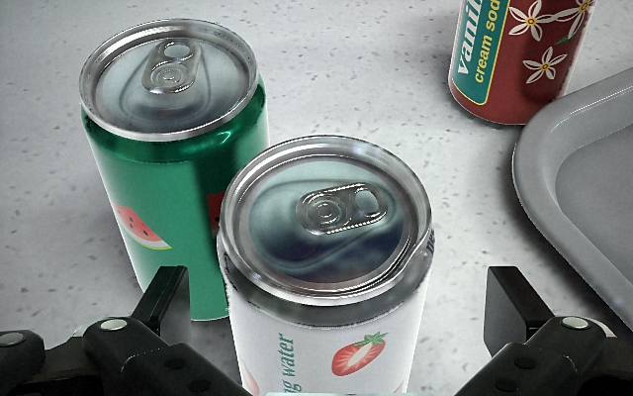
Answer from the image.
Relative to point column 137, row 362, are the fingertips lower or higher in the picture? higher
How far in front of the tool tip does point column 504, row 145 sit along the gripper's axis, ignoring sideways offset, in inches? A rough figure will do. 6
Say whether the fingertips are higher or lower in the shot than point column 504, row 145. lower
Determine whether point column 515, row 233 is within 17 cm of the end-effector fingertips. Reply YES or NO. YES
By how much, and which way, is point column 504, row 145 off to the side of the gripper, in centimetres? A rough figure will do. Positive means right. +8
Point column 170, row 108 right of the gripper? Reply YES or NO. NO
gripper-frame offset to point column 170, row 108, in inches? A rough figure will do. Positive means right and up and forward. (-2, +2, +1)
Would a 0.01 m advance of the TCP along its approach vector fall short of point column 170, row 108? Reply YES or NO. YES
